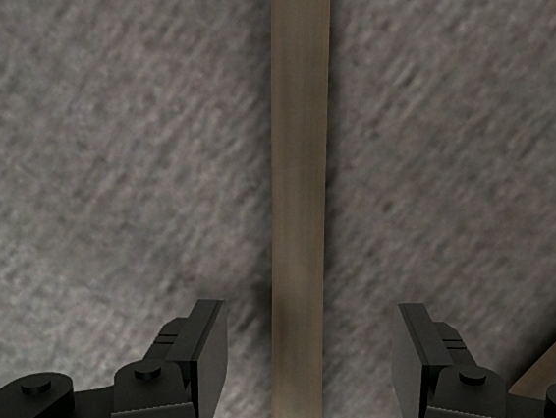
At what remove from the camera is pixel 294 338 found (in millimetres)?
169

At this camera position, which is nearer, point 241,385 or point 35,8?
point 35,8

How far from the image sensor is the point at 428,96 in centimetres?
16.7

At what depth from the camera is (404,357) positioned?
0.459 ft

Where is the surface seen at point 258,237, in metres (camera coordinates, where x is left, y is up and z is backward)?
(0.006, -0.008, -0.179)

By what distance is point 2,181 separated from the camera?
0.590 ft

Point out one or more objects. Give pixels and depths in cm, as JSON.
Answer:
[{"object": "wooden drumstick", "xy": [295, 240], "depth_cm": 16.2}]

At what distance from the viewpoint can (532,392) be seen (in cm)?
17.1

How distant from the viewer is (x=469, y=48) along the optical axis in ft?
0.537

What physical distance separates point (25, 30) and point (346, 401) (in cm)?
14.2

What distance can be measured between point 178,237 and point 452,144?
0.083m

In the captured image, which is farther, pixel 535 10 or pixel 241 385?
pixel 241 385

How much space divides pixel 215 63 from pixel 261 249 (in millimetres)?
54

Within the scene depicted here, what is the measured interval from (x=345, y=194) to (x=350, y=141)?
15 mm

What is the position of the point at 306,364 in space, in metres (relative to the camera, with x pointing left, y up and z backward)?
(-0.008, -0.044, -0.171)

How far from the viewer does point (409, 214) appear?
0.175 metres

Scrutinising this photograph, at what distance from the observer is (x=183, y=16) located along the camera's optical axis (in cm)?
16.6
